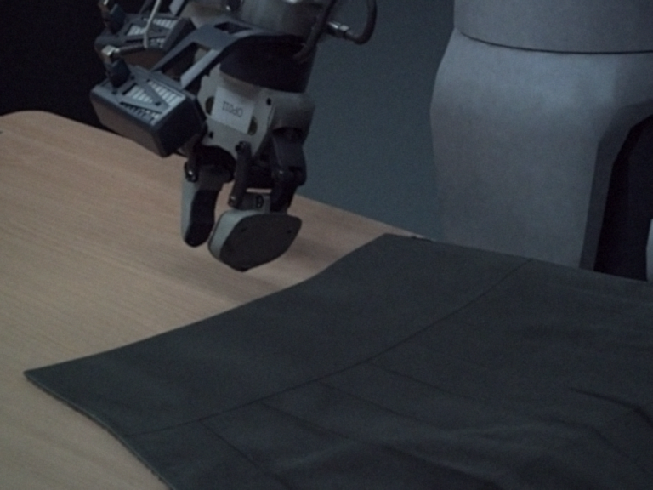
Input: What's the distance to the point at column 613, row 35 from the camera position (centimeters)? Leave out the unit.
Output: 162
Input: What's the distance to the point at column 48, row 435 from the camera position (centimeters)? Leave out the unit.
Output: 130
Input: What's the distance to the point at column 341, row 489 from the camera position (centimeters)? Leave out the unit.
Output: 122
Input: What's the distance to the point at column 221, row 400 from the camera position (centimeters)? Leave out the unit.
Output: 134
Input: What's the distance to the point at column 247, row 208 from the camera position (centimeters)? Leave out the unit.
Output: 133
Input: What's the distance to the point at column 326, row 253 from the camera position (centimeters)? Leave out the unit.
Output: 159
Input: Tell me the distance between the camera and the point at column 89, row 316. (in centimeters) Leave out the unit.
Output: 147
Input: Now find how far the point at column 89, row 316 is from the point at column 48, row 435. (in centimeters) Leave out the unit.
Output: 19
